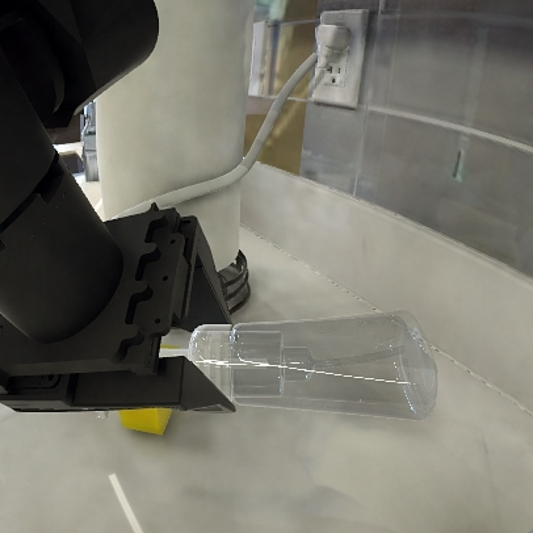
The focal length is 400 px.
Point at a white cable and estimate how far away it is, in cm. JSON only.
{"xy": [331, 38], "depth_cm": 34.0}
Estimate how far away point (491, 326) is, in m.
0.327
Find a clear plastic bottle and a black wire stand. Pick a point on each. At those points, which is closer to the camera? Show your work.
Clear plastic bottle: at (366, 381), depth ≈ 19.9 cm
Black wire stand: at (240, 263), depth ≈ 45.0 cm
Comparison: 19.9 < 45.0
Closer: clear plastic bottle
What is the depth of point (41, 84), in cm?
10.1
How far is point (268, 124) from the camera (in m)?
0.361
